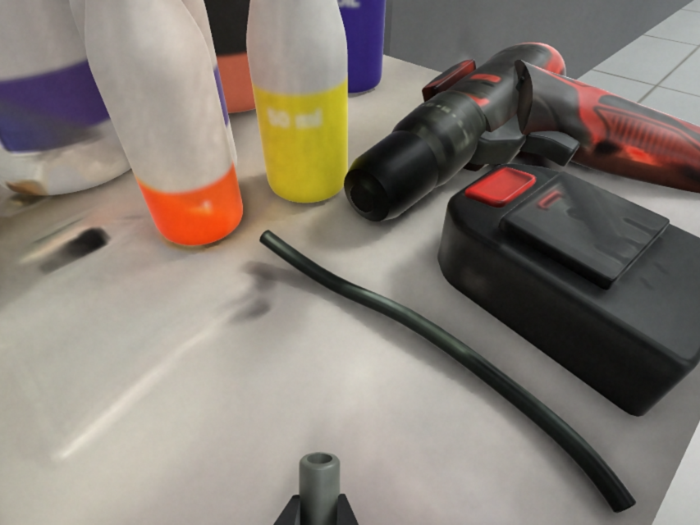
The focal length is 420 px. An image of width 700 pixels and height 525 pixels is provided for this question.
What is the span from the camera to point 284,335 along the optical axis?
18.3 cm

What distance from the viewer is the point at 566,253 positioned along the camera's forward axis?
0.16 m

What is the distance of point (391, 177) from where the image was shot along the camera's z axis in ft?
0.69

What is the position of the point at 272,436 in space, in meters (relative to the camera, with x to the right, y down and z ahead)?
(-0.028, 0.063, 0.152)

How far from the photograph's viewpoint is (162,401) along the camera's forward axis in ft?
0.53

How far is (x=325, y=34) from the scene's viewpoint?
0.622 ft

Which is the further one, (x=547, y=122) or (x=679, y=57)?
(x=679, y=57)

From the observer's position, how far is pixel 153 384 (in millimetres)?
167

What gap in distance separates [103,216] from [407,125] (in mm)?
182

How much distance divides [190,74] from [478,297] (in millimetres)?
155

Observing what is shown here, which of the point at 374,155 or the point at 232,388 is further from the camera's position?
the point at 374,155

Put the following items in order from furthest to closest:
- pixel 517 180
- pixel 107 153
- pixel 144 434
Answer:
pixel 107 153 > pixel 517 180 > pixel 144 434

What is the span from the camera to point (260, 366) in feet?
0.57

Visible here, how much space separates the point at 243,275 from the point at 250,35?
0.11 m

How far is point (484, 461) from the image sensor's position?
5.76 inches

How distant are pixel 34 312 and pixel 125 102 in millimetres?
107

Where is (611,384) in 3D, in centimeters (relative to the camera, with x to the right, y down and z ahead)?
(9.7, 4.5, 15.8)
